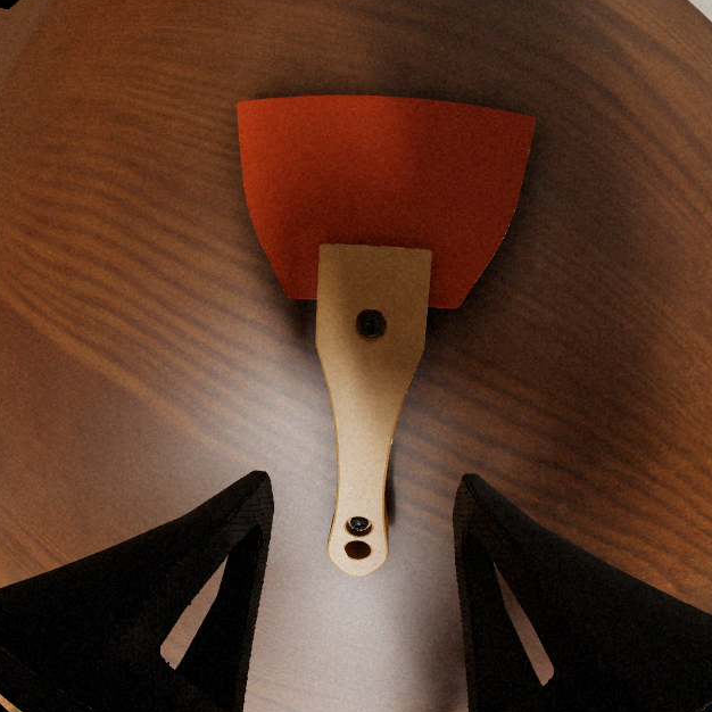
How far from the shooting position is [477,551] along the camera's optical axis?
0.249ft

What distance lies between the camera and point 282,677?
0.600 feet

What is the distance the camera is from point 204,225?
0.12 m

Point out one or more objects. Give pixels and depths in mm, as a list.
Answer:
- orange scraper (350, 232): 108 mm

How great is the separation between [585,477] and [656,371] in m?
0.06

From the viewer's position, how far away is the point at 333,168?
0.340 feet

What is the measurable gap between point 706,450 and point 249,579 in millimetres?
224

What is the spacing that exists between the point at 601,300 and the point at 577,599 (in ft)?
0.40

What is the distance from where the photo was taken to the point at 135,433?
0.15 m

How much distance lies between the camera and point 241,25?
0.10 metres

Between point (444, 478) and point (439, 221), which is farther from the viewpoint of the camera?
point (444, 478)

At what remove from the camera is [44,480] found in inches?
6.41

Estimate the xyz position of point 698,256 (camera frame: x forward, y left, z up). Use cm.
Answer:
(10.7, -15.7, 4.6)

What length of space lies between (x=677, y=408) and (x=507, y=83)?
0.16 m

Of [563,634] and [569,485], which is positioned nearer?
[563,634]

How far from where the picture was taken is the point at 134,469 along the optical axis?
15.0cm

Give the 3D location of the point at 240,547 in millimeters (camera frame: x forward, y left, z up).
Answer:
(79, 30, -48)

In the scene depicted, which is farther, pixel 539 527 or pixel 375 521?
pixel 375 521
